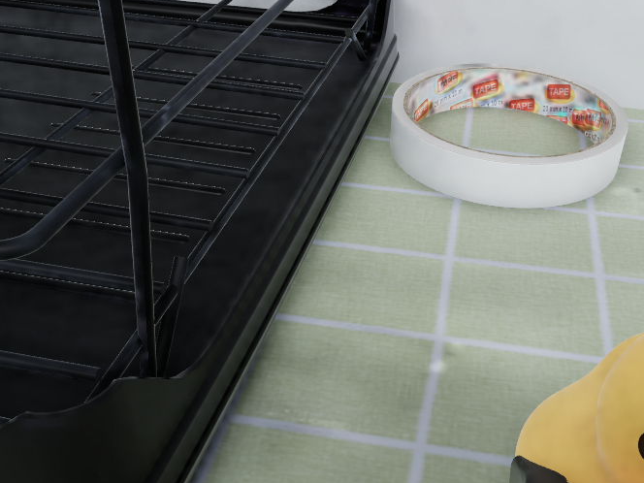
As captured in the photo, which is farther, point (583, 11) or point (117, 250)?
point (583, 11)

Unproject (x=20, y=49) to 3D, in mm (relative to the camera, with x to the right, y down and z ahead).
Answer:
(-134, -85, 353)

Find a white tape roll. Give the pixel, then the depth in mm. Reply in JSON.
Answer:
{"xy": [580, 178], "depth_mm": 260}

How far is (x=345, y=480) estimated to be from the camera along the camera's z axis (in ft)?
0.550

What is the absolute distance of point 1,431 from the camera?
0.133 meters

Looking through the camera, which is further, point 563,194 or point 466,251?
point 563,194

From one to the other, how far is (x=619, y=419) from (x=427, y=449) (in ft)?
0.304

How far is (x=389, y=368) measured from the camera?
197 millimetres

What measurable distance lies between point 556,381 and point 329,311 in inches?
2.60

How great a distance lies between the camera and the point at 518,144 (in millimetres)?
302

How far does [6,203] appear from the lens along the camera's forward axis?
24.5 centimetres

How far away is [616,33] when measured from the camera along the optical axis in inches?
13.92

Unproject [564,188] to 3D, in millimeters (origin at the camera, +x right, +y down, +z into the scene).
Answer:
(85, -19, 260)

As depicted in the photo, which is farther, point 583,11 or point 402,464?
point 583,11

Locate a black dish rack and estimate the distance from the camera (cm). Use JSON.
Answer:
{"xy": [29, 403], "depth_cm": 17.3}

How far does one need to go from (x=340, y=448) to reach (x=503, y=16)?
0.849ft

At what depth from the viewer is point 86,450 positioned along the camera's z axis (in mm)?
135

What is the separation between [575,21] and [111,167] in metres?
0.287

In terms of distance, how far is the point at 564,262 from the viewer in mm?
236
